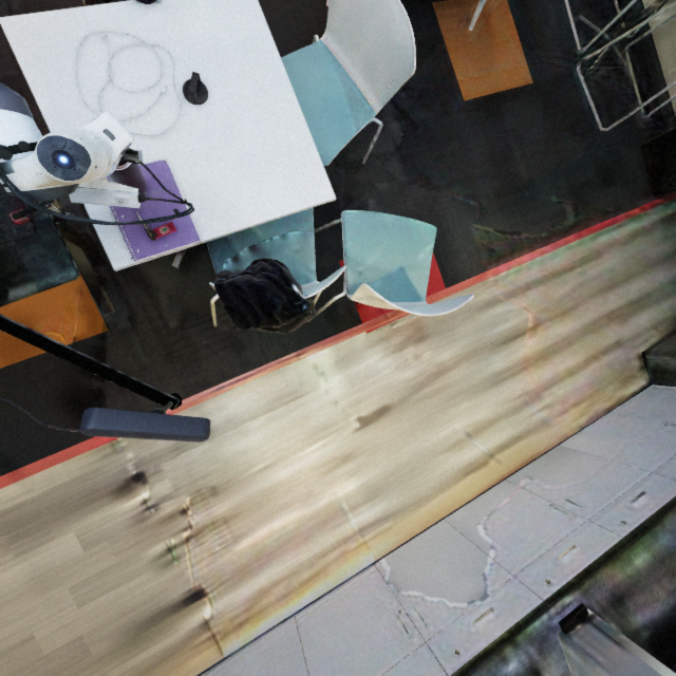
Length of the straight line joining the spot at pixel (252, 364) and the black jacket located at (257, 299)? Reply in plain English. The segment joining the spot at pixel (252, 364) and the black jacket located at (257, 299) has a length of 0.97 m.
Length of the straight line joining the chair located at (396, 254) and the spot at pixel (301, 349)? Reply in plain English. The segment joining the chair located at (396, 254) and the spot at pixel (301, 349) has a length of 0.73 m.
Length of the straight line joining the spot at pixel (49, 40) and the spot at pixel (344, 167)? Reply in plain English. The segment joining the spot at pixel (49, 40) and the spot at pixel (344, 167) has a length of 1.36 m.
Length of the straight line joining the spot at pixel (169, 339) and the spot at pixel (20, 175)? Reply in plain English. The segment joining the spot at pixel (169, 339) and the spot at pixel (20, 175) has a length of 1.25 m.
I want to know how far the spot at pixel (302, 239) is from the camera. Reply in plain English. Measured from the camera, the spot at pixel (302, 239) is 1.50 m away.
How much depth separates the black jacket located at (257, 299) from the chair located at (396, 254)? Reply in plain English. The offset in depth of the chair located at (396, 254) relative to the black jacket located at (257, 299) is 0.64 m.
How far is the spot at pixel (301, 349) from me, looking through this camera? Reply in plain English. The camera sees the spot at pixel (301, 349) at a depth of 1.98 m.
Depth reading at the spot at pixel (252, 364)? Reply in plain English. In camera coordinates, the spot at pixel (252, 364) has a depth of 1.90 m.
